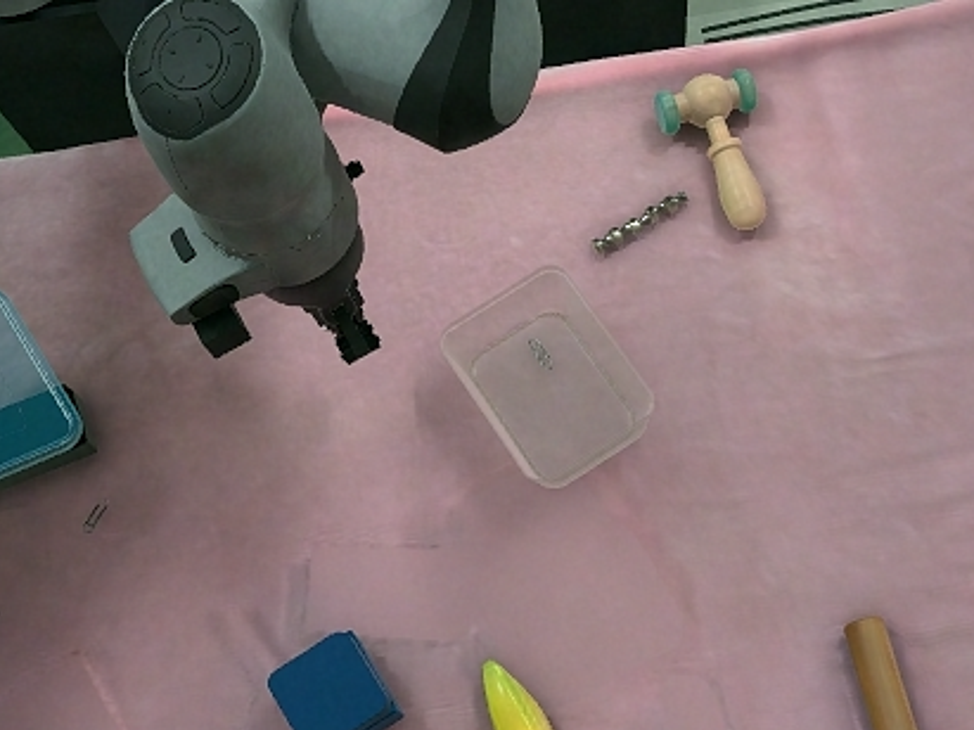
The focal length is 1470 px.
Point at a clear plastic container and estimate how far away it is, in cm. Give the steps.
Position in the image: (503, 382)
Endpoints: (495, 295), (606, 459)
Size in pixels = sqrt((606 - 495)^2 + (459 - 295)^2) = 198 px
Actual size: about 14.4 cm
Distance = focal length * actual size / size in pixels = 1470 * 14.4 / 198 = 106.9 cm
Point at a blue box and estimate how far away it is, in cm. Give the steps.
Position in the image: (335, 702)
Endpoints: (289, 724), (376, 670)
Size in pixels = sqrt((376 - 289)^2 + (724 - 670)^2) = 102 px
Actual size: about 6.7 cm
Distance = focal length * actual size / size in pixels = 1470 * 6.7 / 102 = 96.6 cm
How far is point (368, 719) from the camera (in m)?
0.974
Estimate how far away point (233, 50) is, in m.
0.697
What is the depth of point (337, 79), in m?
0.759
